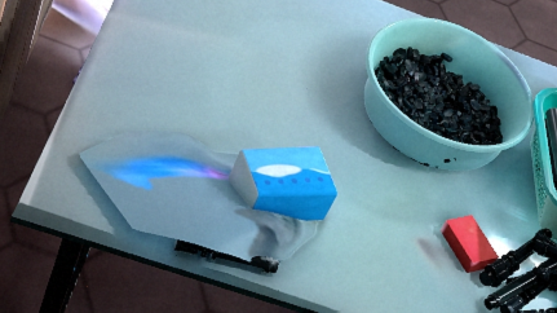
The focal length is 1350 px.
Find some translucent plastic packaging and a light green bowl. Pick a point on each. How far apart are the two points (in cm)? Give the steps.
Translucent plastic packaging: pixel (193, 192), depth ≈ 198.2 cm
Light green bowl: pixel (388, 122), depth ≈ 222.5 cm
Gap in the image plane ≈ 29.5 cm
Depth gap = 222.5 − 198.2 = 24.3 cm
Distance = √(gap in the image plane² + depth gap²) = √(29.5² + 24.3²) = 38.2 cm
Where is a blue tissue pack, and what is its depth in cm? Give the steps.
Pixel: (264, 175)
Edges: (234, 187), (333, 182)
Size in the image = √((333 − 234)² + (187 − 182)²) = 99 px
Actual size ≈ 14.8 cm
Distance = focal length × actual size / size in the image = 1350 × 14.8 / 99 = 201.8 cm
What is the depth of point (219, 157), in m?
2.09
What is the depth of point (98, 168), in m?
1.96
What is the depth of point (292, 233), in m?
2.01
